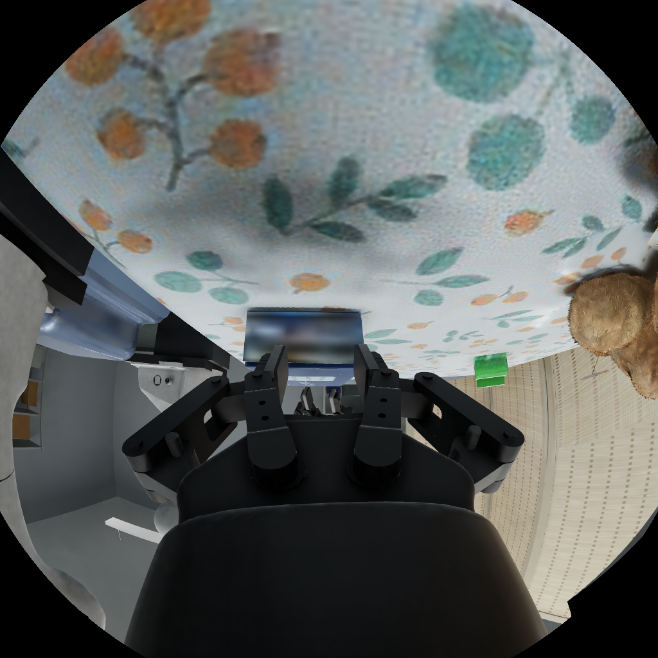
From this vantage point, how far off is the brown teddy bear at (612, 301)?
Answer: About 10.1 cm from the camera.
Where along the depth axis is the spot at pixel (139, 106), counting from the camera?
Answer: The spot at pixel (139, 106) sits about 4.1 cm away.
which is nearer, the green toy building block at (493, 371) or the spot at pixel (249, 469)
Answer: the spot at pixel (249, 469)
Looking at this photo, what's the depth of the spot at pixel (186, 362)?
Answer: That's 45.1 cm.
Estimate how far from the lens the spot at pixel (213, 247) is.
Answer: 11.8 cm, roughly.
